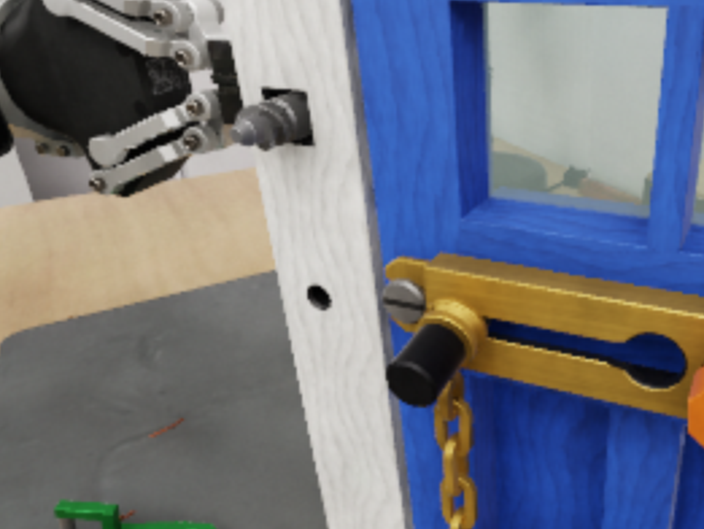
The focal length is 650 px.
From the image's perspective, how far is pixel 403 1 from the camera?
6.09 inches

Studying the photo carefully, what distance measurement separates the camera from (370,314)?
0.667 ft

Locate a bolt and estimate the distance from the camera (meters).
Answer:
[279, 112], 0.182 meters

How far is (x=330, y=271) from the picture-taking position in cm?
20.5

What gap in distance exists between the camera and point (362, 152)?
0.183 meters

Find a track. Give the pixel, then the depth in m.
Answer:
(681, 317), 0.134 m

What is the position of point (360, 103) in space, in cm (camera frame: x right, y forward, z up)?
(0.5, 17.8, 4.2)

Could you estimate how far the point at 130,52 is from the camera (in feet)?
0.841

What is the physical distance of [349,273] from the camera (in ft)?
0.660

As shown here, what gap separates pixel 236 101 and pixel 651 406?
0.173 m

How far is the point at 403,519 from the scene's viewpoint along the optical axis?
0.239 metres

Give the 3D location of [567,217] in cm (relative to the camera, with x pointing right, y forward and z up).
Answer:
(5.8, 16.4, 1.3)

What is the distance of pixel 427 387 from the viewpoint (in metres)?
0.151
